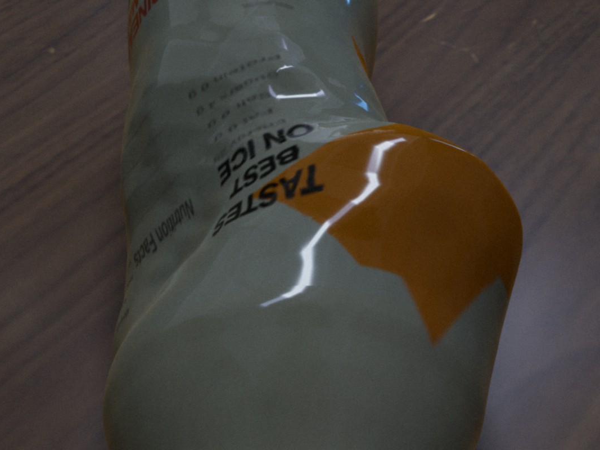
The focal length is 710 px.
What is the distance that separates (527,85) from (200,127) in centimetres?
13.2

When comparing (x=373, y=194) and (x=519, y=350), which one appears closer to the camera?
(x=373, y=194)

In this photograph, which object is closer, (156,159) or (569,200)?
(156,159)

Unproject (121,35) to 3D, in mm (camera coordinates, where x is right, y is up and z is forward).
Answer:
(-63, 67, 249)

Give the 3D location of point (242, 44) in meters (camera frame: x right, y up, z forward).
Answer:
(-0.011, 0.034, 0.134)

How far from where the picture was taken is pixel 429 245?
10.6 centimetres

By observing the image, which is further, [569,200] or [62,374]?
[569,200]

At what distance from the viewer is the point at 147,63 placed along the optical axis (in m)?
0.150

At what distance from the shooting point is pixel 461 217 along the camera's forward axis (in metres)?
0.109

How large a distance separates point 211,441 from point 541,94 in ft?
0.561

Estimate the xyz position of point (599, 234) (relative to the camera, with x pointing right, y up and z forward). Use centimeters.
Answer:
(7.9, -0.2, 18.8)

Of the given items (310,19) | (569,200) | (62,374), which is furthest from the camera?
(569,200)

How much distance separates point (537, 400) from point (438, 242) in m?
0.071

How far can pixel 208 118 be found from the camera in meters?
0.133

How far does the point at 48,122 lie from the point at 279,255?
147 millimetres

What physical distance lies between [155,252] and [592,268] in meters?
0.111

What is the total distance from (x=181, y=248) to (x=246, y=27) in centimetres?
4.4

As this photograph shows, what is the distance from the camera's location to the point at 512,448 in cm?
15.2

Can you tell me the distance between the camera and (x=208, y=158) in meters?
0.131

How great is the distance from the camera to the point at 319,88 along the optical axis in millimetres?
129

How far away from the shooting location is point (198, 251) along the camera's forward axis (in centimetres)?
11.3

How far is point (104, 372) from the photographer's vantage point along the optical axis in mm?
166

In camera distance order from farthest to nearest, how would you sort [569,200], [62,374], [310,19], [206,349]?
[569,200] > [62,374] > [310,19] > [206,349]
